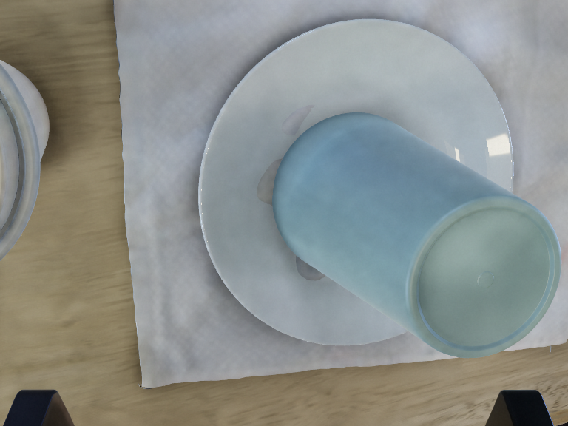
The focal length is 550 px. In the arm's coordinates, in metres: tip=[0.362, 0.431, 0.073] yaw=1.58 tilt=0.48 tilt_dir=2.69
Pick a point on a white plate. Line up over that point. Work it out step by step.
White plate: pixel (424, 69)
Spot straight below the gripper: (212, 203)
Error right in the image ≈ 0.111 m
Error up in the image ≈ 0.063 m
Image right, in the arm's axes = (cos(yaw), sin(yaw)) = (cos(1.58), sin(1.58)) = (-0.009, 1.000)
Image up, in the arm's axes = (-sin(yaw), cos(yaw)) = (-1.000, -0.009)
Move = error right · image right + error up · image up = 0.111 · (-0.009, 1.000) + 0.063 · (-1.000, -0.009) = (-0.064, 0.110) m
New position = tip + move = (0.362, 0.431) + (-0.064, 0.110) = (0.298, 0.541) m
Distance to move = √((-0.064)² + 0.110²) = 0.127 m
Lined up to begin with (within 0.02 m)? 0.127 ≥ 0.02, so no
